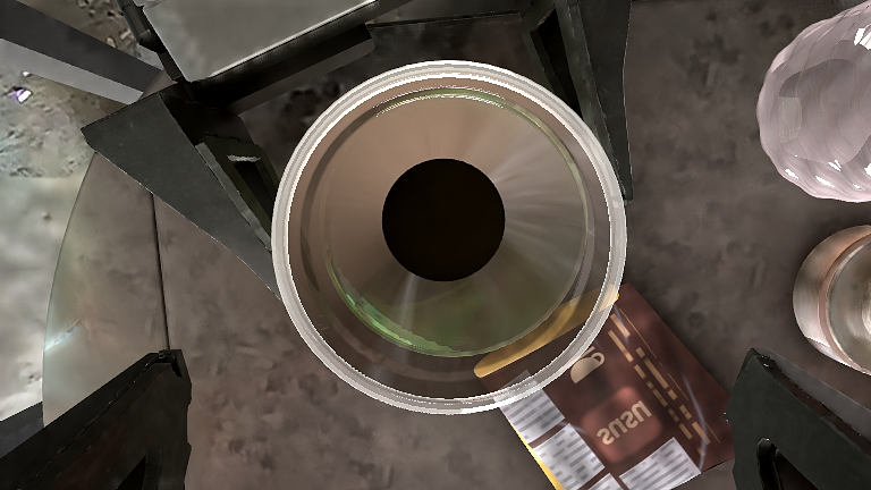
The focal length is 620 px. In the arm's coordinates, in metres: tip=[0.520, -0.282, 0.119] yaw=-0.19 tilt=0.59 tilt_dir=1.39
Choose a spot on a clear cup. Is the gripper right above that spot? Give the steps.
Clear cup: at (429, 158)
Where the gripper would land: (449, 295)
Gap right in the picture ~ -0.006 m
Gap up in the picture ~ 0.044 m
Picture right, in the arm's axes = (cos(yaw), sin(yaw)) = (cos(-0.19), sin(-0.19)) = (0.982, -0.189)
Picture up, in the arm's axes = (-sin(yaw), cos(yaw)) = (0.189, 0.982)
Move = gap right * picture right + gap up * picture up = -0.006 * (0.982, -0.189) + 0.044 * (0.189, 0.982) = (0.002, 0.044) m
Target = tip + move = (0.520, -0.282) + (0.002, 0.044) = (0.522, -0.238) m
Distance to move = sqrt(0.002**2 + 0.044**2) = 0.044 m
Lined up (within 0.02 m)? 0.044 >= 0.02, so no
